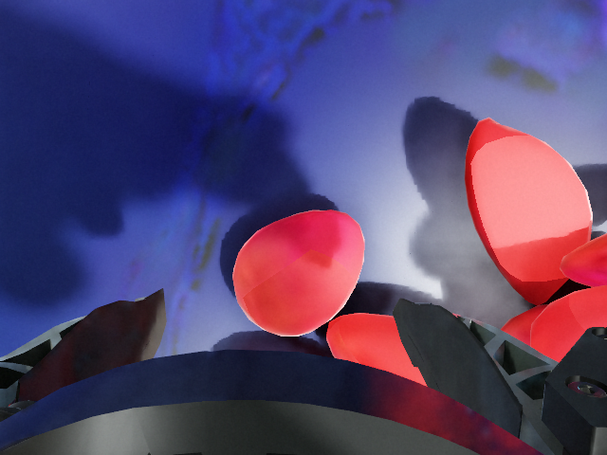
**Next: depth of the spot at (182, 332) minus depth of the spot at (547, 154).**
57 mm

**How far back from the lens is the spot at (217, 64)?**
200 mm

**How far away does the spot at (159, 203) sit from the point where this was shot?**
211 mm

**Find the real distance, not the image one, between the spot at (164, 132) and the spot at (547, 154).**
155 mm

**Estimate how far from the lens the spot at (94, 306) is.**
220 mm

